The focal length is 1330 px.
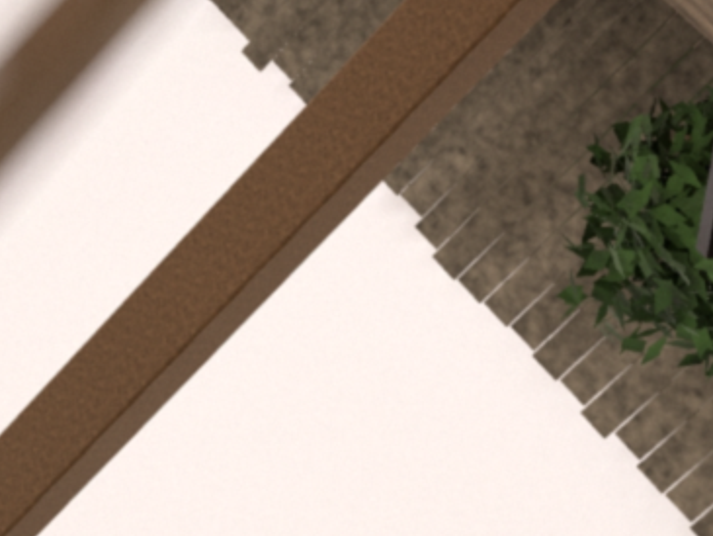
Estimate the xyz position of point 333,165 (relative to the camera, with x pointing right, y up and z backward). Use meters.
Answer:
(-0.019, 0.082, -1.060)

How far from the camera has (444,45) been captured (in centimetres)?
103.2

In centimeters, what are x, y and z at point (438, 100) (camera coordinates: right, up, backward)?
(6.4, 13.2, -106.1)

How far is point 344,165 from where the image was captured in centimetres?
105.6

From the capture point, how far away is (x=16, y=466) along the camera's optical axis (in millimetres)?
1150

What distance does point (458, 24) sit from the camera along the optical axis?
1.030 metres

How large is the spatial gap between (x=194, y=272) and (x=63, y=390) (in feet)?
0.531

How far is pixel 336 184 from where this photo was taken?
1.058 meters

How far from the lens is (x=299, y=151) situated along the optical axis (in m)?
1.071

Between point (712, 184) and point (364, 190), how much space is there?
100.3 cm

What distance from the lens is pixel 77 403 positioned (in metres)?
1.132

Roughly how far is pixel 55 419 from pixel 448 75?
0.446 meters

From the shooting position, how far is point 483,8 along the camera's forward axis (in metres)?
1.023

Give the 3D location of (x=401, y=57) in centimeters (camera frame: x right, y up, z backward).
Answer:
(3.5, 16.4, -104.4)

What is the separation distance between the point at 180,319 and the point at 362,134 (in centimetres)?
21.7

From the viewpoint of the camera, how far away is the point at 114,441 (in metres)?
1.159

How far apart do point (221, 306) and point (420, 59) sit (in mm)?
255

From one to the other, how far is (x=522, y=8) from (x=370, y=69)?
4.91 inches
